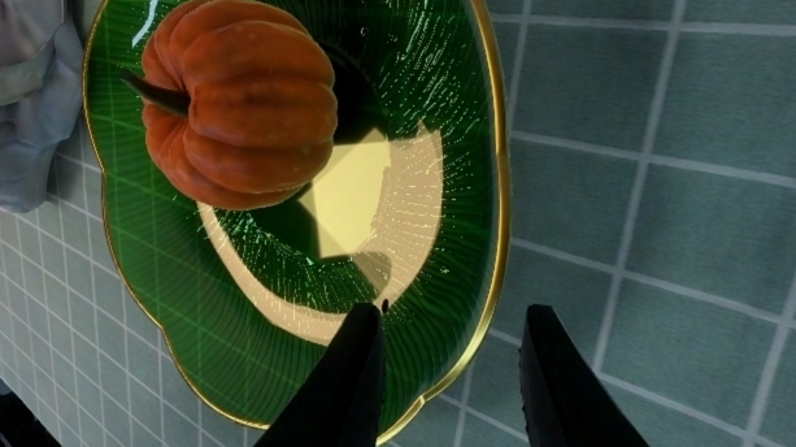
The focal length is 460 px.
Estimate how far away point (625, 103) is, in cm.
14.5
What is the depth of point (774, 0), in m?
0.122
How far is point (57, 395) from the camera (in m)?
0.446
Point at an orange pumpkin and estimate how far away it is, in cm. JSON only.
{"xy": [213, 108], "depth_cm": 15.5}
